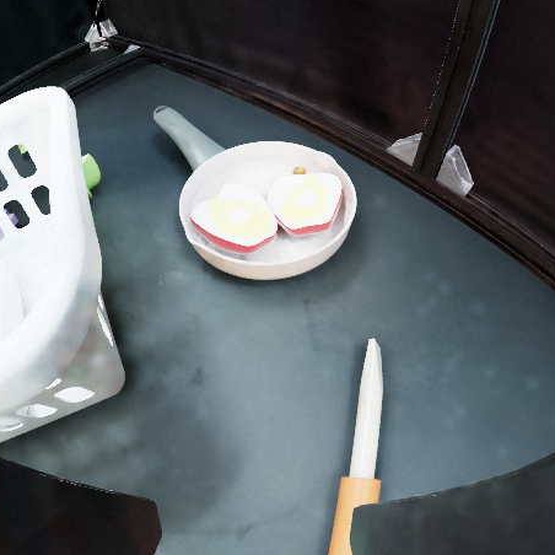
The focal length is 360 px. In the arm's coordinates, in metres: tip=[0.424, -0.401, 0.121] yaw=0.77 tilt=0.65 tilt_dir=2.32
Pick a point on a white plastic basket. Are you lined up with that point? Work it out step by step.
White plastic basket: at (75, 343)
Going straight down, the gripper lands at: (267, 502)
Gap right in the picture ~ -0.056 m
Gap up in the picture ~ 0.046 m
Picture right, in the arm's axes = (cos(yaw), sin(yaw)) = (cos(0.77), sin(0.77)) = (0.718, 0.696)
Picture up, in the arm's axes = (-sin(yaw), cos(yaw)) = (-0.696, 0.718)
Move = gap right * picture right + gap up * picture up = -0.056 * (0.718, 0.696) + 0.046 * (-0.696, 0.718) = (-0.072, -0.006) m
New position = tip + move = (0.424, -0.401) + (-0.072, -0.006) = (0.352, -0.407) m
Length of the move = sqrt((-0.072)**2 + (-0.006)**2) = 0.072 m
Lined up (within 0.02 m)? 0.072 >= 0.02, so no
